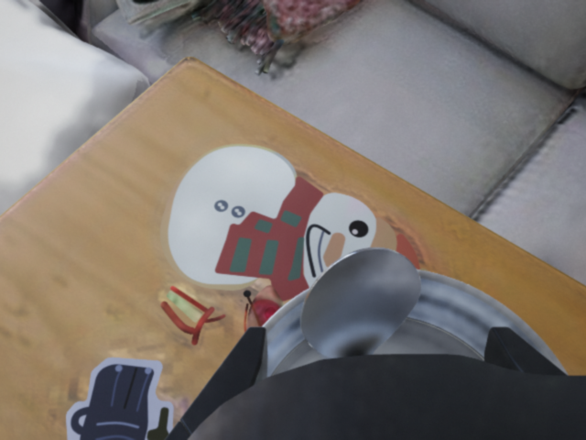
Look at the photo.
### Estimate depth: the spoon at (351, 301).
0.166 m

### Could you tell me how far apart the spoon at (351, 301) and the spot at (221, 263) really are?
0.146 m

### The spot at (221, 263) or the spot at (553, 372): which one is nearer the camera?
the spot at (553, 372)

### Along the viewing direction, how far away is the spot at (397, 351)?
0.202 m

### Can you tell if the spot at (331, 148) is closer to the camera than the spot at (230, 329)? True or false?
false

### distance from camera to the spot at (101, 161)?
0.331 m

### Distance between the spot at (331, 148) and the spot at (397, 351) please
0.166 m

